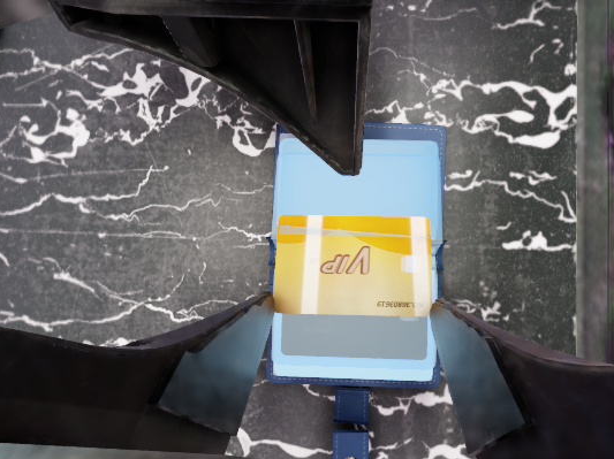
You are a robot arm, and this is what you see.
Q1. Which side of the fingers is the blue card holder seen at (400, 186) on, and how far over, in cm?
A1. Right: 2.6cm.

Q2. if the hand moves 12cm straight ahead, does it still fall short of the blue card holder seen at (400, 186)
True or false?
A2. False.

